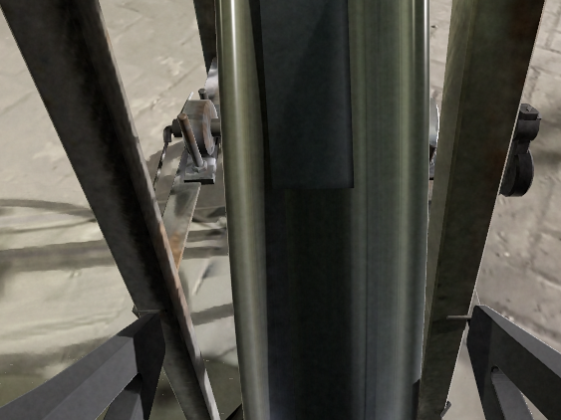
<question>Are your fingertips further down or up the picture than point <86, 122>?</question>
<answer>down</answer>
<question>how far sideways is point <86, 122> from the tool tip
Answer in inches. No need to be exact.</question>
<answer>left by 4</answer>
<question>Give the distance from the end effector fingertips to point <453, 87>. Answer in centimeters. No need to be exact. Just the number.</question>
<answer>12</answer>
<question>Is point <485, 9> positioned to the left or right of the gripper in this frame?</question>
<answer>right</answer>
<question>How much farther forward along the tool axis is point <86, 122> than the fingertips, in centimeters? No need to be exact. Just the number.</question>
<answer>9</answer>
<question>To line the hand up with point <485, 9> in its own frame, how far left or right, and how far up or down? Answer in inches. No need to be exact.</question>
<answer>right by 2, then up by 3</answer>
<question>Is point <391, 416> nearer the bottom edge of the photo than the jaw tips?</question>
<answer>yes</answer>
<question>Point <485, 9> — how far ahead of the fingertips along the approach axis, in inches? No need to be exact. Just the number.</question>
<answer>3</answer>
